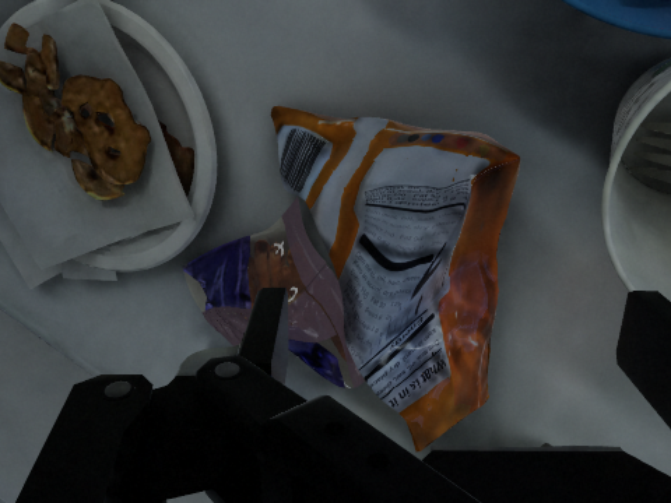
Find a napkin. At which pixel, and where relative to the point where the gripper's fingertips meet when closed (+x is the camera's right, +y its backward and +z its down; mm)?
(49, 213), offset (-192, -178, -35)

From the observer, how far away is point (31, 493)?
8.2cm

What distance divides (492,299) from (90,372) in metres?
0.284

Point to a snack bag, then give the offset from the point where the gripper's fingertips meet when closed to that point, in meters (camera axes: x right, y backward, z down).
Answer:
(404, 280), offset (-0.001, -0.083, -0.002)

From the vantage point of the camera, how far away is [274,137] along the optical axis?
320 mm

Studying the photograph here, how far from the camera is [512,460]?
3.73 inches

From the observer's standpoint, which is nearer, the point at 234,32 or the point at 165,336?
the point at 234,32

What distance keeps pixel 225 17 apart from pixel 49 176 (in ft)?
0.451

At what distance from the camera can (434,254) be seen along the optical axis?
0.245m

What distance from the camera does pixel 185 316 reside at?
1.249 ft

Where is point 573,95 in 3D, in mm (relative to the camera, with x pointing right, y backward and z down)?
(105, -271, -68)

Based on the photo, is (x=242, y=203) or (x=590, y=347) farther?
(x=242, y=203)

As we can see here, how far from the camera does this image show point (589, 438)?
0.330 m

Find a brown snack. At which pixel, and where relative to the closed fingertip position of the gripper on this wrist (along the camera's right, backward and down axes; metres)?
(97,148), offset (-0.159, -0.163, -0.069)

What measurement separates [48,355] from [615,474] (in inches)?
15.91

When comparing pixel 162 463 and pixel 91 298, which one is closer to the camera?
pixel 162 463

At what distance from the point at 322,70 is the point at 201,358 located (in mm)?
207

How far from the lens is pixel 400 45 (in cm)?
28.5

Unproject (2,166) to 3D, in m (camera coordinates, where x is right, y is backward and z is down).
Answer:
(-0.184, -0.339, -0.047)

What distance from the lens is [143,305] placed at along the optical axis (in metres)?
0.387
